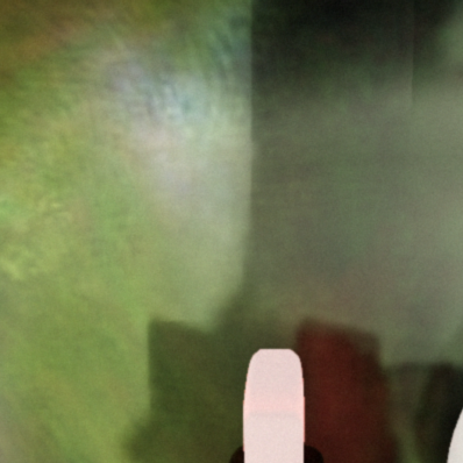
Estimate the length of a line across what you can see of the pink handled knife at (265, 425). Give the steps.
Physical size ≈ 1.0 cm
Opposite edges: (243, 425), (303, 425)
Size in the image = 303 − 243 = 60 px
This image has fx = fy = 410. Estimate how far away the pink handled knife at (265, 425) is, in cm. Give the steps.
Distance from the camera = focal length × physical size / size in the image = 410 × 1.0 / 60 = 6.8 cm
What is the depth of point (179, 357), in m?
0.12
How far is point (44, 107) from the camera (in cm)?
9.8
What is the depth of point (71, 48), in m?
0.09
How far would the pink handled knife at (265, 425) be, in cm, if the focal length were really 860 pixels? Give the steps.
Distance from the camera = focal length × physical size / size in the image = 860 × 1.0 / 60 = 14.3 cm
